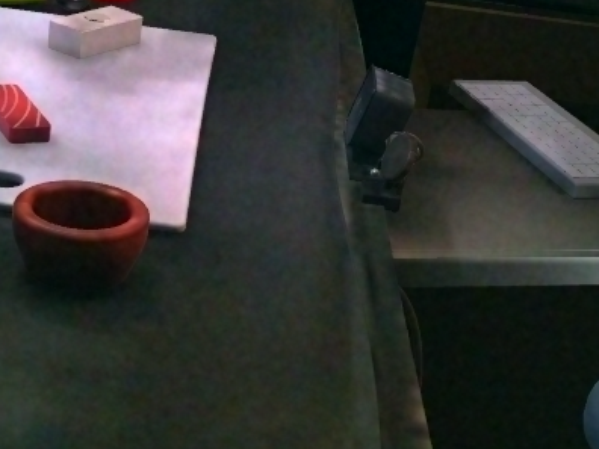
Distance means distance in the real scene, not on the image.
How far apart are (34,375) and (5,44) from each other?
442mm

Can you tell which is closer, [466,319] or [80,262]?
[80,262]

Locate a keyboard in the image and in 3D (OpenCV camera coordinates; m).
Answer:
[593,171], at (0.338, -0.061, 1.626)

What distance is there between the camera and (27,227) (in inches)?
26.41

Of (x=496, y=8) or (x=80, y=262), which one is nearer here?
(x=80, y=262)

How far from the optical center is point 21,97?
0.87 metres

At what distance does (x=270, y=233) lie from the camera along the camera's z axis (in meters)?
0.79

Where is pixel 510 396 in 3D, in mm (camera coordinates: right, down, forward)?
(226, 185, 1512)

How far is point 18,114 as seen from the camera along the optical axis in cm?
84.5

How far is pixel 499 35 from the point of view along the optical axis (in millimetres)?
2789

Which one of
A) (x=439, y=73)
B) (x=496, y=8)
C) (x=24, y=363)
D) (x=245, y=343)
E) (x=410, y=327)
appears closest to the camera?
(x=24, y=363)

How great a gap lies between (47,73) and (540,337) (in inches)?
28.37

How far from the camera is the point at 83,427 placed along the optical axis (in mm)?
584

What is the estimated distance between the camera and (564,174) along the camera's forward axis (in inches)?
63.37

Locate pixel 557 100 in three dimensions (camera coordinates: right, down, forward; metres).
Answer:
(0.449, -0.217, 2.460)

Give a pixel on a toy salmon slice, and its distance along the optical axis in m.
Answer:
(11, 99), 0.866 m

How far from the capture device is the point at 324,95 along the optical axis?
1.02m

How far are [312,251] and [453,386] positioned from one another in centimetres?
74.1

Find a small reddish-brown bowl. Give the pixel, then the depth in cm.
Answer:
(88, 238), 66.6 cm

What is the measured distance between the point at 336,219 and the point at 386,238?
32 millimetres
